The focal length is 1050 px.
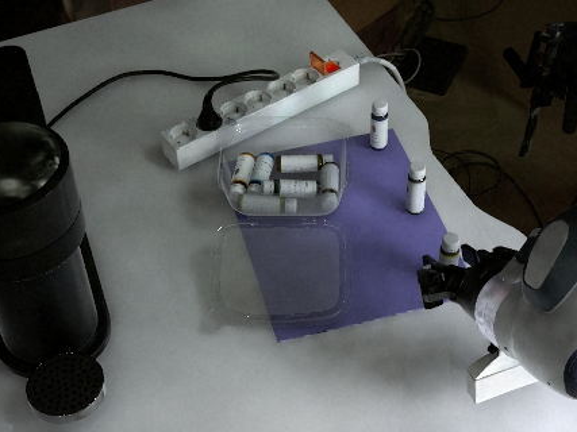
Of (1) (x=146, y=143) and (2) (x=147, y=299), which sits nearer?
(2) (x=147, y=299)

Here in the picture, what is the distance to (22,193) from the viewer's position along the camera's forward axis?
1.005 metres

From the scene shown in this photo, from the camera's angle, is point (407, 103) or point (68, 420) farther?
point (407, 103)

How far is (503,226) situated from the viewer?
137.5 centimetres

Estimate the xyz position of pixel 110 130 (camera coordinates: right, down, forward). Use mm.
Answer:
(-262, -126, 1540)

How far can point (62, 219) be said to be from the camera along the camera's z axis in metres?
1.054

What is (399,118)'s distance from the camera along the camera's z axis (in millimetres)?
1536

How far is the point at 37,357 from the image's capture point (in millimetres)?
1214

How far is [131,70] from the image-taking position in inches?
64.53

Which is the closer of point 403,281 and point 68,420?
point 68,420

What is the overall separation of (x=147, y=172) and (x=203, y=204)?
10.6 centimetres

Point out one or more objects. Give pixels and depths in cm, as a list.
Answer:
- white bottle (330,172): 141.5 cm
- black coffee machine (41,308): 115.7 cm
- black power cord (216,87): 143.3 cm
- white power strip (264,104): 153.2 cm

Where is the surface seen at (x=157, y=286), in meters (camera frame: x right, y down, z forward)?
(-0.165, 0.089, 1.321)

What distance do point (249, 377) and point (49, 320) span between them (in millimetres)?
237

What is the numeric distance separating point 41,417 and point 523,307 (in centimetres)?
53.7

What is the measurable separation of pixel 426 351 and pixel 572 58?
22.51 inches

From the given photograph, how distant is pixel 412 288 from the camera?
1.302 m

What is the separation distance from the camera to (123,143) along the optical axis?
1.517 meters
